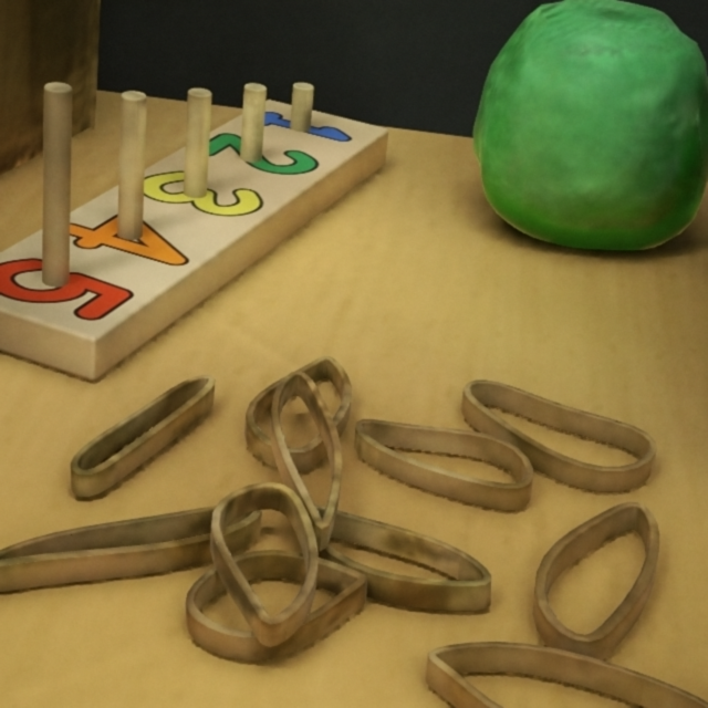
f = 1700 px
Need depth of the wooden peg board at pixel 139,272 from the camera.
(1) 18.4 inches
(2) 11.4 inches
Answer: (1) 18.4 inches
Would you say the green ball at pixel 582,151 is behind pixel 454,493, depth-wise, from the camera's view?
(1) No
(2) Yes
Answer: (2) Yes
Find how much deeper pixel 551,297 is than pixel 328,370 in this image.
(1) 0.7 inches
(2) 1.4 inches
(3) 2.7 inches
Answer: (3) 2.7 inches
What's the range from the camera to pixel 541,74?
(1) 20.9 inches
(2) 13.8 inches
Answer: (1) 20.9 inches
Tell me the distance between the camera and pixel 124,107.
(1) 80.8 inches
(2) 168.4 inches
(3) 18.6 inches
(4) 38.7 inches
Answer: (3) 18.6 inches
What's the z-distance of pixel 209,391 from the camera?
(1) 16.5 inches
(2) 8.7 inches
Answer: (1) 16.5 inches
Where along the depth axis is pixel 630,343, counting from the camera?
(1) 4.6 inches
(2) 7.4 inches
(3) 11.9 inches
(4) 19.2 inches
Answer: (4) 19.2 inches
